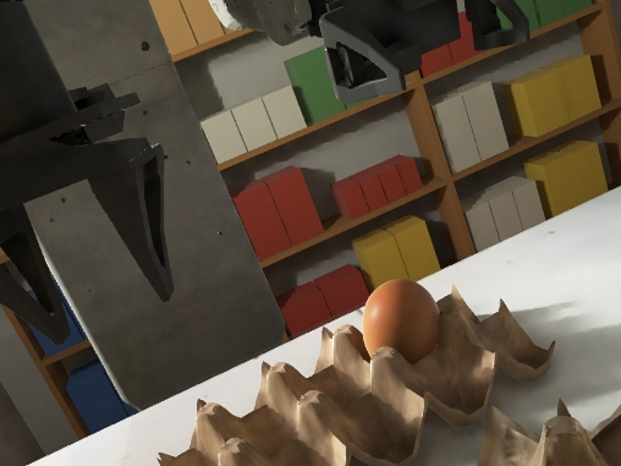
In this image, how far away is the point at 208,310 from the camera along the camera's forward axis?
2.065ft

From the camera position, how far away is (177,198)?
59.9cm

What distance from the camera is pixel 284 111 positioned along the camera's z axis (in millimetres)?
2143

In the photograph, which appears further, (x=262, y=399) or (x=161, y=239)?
(x=262, y=399)

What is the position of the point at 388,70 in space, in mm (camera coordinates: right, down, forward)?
(50, -104, 400)

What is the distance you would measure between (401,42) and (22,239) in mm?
307

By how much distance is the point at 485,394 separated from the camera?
1.059 ft

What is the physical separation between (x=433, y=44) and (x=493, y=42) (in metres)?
0.06

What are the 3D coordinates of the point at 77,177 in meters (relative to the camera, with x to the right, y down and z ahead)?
(-0.101, -0.024, 0.270)

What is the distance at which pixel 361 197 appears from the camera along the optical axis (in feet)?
7.48

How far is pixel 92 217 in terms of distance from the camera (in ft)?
1.91

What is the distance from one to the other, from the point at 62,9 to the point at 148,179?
247 millimetres

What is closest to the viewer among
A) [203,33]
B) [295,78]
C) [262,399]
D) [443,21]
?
[262,399]

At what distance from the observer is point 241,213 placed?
2.19 metres

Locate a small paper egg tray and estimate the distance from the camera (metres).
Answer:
(285, 429), 0.357 metres

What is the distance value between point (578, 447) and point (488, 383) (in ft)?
0.34

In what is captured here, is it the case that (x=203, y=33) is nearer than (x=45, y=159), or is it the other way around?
(x=45, y=159)

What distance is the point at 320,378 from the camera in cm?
37.5
